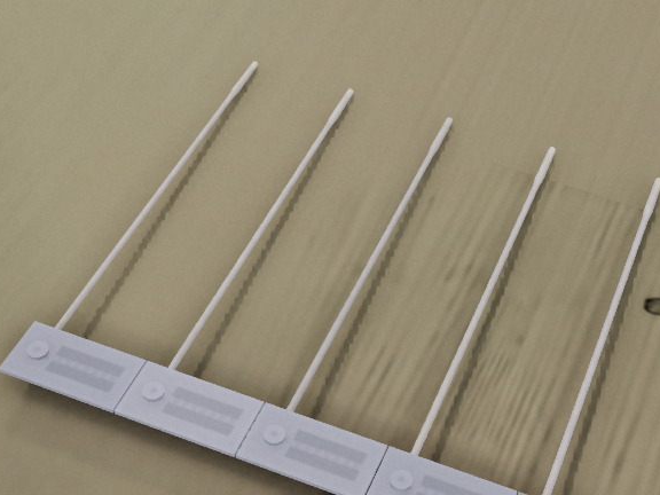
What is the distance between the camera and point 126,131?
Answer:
18.6 inches
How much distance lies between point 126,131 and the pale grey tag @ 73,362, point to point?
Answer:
4.3 inches
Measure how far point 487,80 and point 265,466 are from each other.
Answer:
7.5 inches
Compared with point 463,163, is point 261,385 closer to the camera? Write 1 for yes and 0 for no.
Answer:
1
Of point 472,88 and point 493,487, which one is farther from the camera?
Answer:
point 472,88
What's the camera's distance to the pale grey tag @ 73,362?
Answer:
15.5 inches
